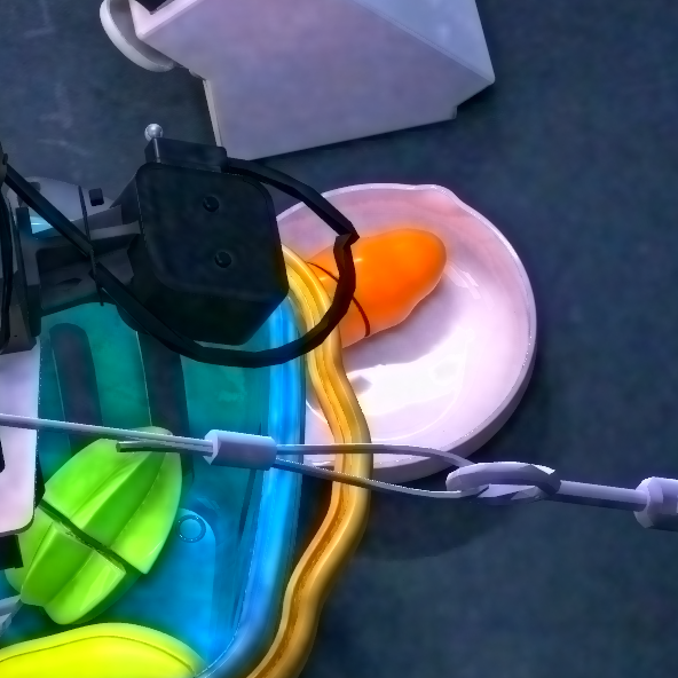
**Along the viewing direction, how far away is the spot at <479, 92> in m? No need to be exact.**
1.6

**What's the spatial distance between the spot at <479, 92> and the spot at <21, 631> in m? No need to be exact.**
0.3

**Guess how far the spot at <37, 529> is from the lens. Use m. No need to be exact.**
1.5

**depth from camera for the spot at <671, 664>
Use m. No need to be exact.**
1.5

